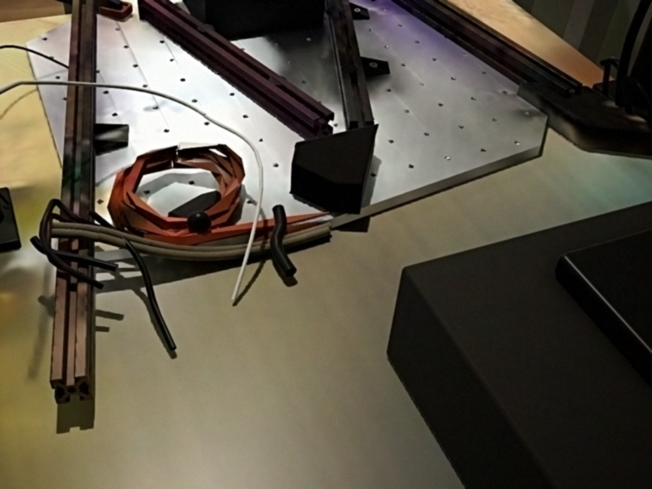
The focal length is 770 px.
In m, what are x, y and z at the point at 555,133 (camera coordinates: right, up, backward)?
(0.233, 0.113, -0.786)

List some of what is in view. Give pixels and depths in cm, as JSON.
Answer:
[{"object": "cord", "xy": [61, 83], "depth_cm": 59.2}, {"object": "black cords", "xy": [631, 35], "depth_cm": 74.1}]

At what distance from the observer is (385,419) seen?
0.521 m

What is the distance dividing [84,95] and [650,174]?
54.1cm

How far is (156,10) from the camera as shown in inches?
33.26

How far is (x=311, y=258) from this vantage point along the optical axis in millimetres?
629

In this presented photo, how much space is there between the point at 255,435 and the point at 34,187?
0.316 metres

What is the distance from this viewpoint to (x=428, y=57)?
0.858m

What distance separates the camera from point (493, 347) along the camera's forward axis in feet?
1.493

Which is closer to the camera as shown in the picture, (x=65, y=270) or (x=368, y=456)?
(x=368, y=456)

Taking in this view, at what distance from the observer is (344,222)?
0.662m

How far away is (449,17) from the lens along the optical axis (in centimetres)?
88.0

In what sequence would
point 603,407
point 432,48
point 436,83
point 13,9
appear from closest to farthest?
point 603,407, point 436,83, point 432,48, point 13,9

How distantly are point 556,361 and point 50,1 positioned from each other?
102.85 inches

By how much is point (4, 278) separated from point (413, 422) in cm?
32.5

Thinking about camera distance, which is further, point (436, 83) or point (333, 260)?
point (436, 83)

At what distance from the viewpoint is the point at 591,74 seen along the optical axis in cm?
87.7

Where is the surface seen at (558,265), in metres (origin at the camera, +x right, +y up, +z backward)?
(0.149, -0.013, -0.494)
